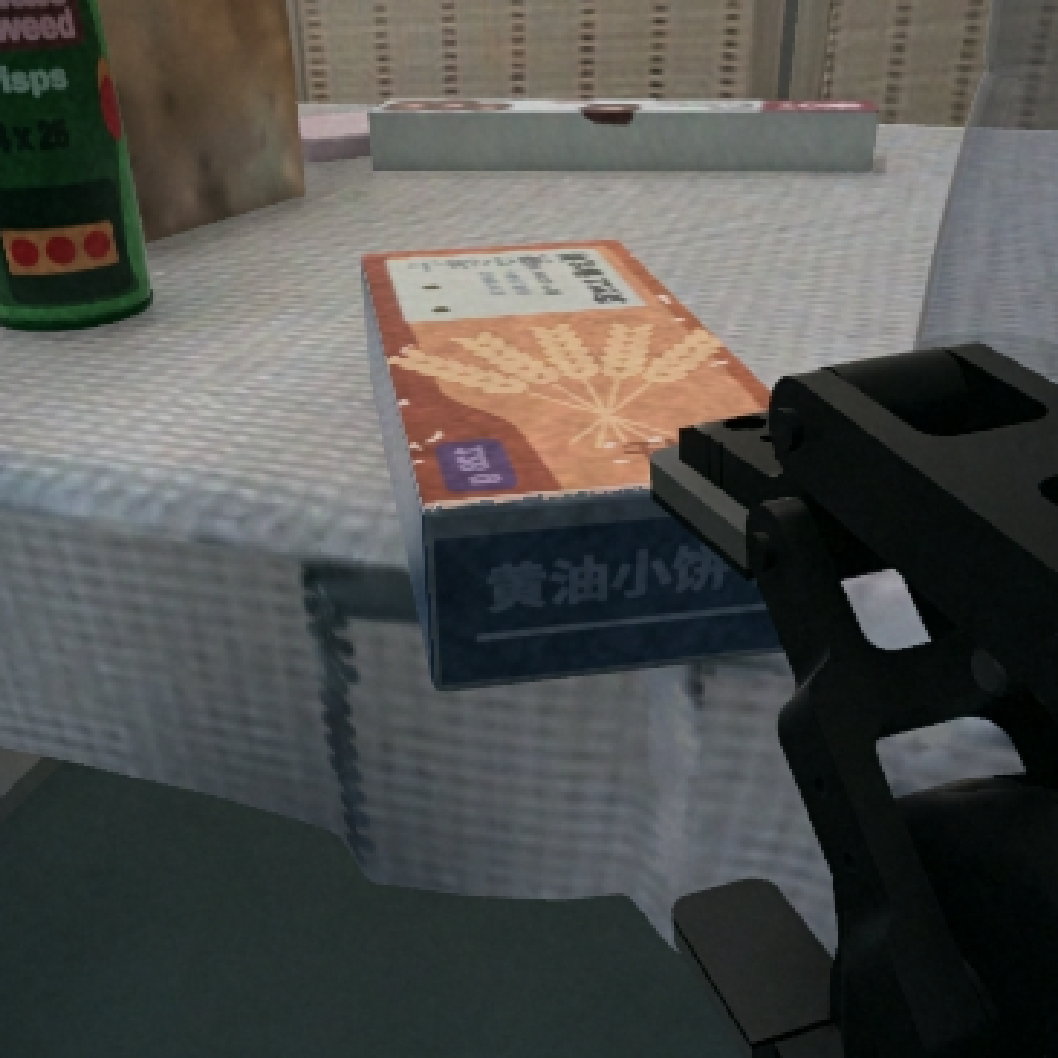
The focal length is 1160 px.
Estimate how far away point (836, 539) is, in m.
0.139
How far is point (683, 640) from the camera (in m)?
0.260
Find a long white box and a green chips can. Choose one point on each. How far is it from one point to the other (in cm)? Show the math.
Long white box: at (429, 140), depth ~ 74.4 cm
Green chips can: at (44, 67), depth ~ 42.6 cm
Gap in the image plane ~ 15.2 cm
Depth gap = 74.4 - 42.6 = 31.8 cm
Straight-line distance = sqrt(gap in the image plane**2 + depth gap**2) = sqrt(15.2**2 + 31.8**2) = 35.2 cm
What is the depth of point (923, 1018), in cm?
11.8
